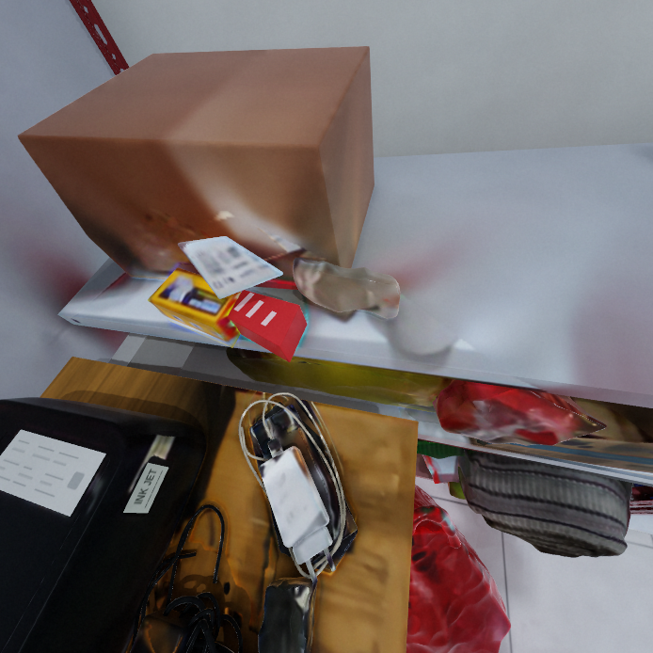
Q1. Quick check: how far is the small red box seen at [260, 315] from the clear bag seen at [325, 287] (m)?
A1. 0.074 meters

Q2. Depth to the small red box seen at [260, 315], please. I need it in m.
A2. 0.294 meters

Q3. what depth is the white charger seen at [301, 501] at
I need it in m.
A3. 0.268 meters

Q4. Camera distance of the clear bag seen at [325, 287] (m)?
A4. 0.286 meters

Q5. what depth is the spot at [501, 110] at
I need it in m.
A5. 0.484 meters

